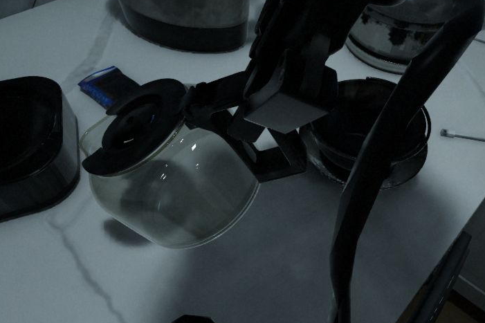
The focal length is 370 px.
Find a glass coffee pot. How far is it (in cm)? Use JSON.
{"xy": [136, 159], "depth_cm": 24.3}
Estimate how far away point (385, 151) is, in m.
0.057
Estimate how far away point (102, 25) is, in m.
0.529
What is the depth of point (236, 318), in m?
0.293
